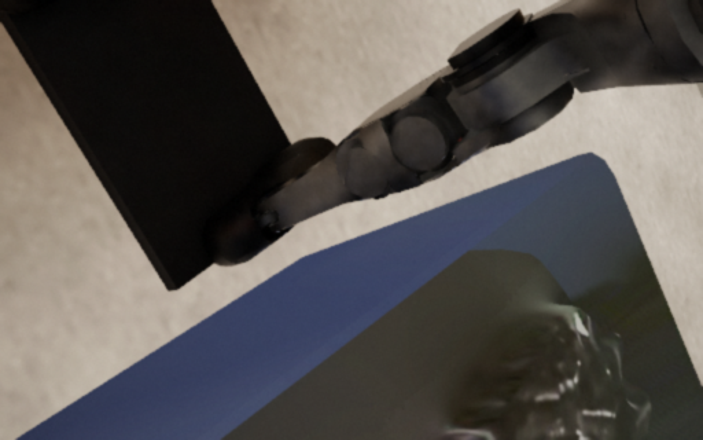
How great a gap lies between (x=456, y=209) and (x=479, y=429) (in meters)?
0.193

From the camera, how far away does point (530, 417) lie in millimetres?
639

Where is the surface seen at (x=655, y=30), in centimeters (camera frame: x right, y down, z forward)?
(17.6, -10.9, 47.8)

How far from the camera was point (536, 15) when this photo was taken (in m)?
0.624

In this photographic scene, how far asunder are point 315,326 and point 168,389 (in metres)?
0.128

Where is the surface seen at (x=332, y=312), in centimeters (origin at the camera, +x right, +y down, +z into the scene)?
(-1.3, 6.3, 56.2)

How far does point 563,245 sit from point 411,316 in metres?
0.182

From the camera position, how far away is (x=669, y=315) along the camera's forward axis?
721 millimetres

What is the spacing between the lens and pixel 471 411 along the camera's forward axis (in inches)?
25.41

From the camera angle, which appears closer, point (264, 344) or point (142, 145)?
point (264, 344)

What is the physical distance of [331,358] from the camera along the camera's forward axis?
0.609 m

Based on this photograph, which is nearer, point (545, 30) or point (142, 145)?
point (545, 30)

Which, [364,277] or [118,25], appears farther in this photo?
[118,25]

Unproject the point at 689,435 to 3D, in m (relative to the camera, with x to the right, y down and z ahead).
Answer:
(0.311, 0.198, 0.758)

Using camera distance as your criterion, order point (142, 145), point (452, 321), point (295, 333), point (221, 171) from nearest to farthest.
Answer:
1. point (295, 333)
2. point (452, 321)
3. point (142, 145)
4. point (221, 171)

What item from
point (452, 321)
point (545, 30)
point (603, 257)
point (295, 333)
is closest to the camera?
point (295, 333)

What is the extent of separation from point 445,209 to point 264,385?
33.1 cm

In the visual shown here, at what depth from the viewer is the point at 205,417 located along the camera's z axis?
18.24 inches

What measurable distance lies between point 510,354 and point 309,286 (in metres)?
0.180

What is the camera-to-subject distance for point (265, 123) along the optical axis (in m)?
0.920

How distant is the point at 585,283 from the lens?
0.755 m

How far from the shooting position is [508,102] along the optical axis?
61.5cm

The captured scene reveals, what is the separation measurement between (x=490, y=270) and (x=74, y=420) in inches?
14.59
